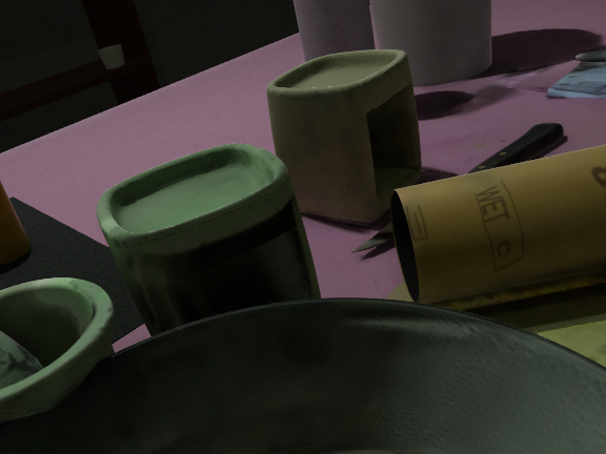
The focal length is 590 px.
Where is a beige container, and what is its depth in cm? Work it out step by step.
Location: (324, 149)
Edge pixels: (274, 148), (418, 128)
Apparent size = sqrt((418 - 274)^2 + (148 - 128)^2) = 145 px
Actual size ≈ 10.4 cm
Depth = focal length * actual size / apparent size = 590 * 10.4 / 145 = 42.3 cm
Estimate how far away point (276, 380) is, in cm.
23.6
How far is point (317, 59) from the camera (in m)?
0.440
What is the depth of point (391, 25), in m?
0.623
